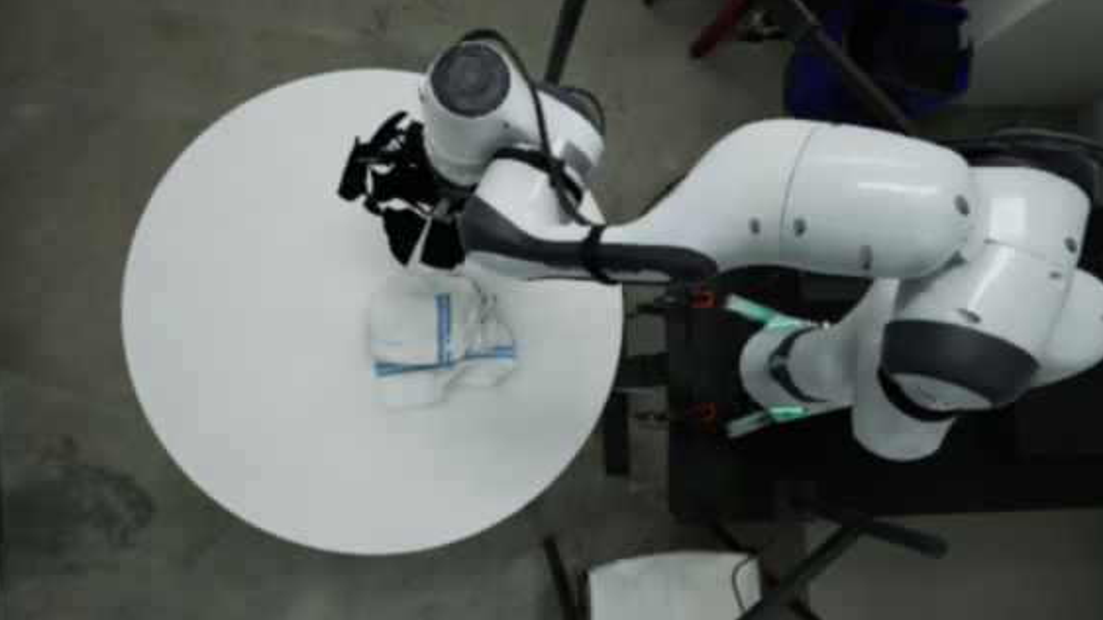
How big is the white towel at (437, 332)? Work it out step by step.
True size ≈ 24.2 cm
Edges: (369, 350), (500, 317)
Apparent size = √((500 - 369)² + (350 - 317)²) = 135 px
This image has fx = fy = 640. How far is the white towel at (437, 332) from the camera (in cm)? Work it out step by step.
Distance = focal length × true size / apparent size = 640 × 24.2 / 135 = 114.7 cm
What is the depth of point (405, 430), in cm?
118.2
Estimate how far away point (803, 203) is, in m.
0.45
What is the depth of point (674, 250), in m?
0.51
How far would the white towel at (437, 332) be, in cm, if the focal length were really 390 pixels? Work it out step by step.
Distance = focal length × true size / apparent size = 390 × 24.2 / 135 = 69.9 cm
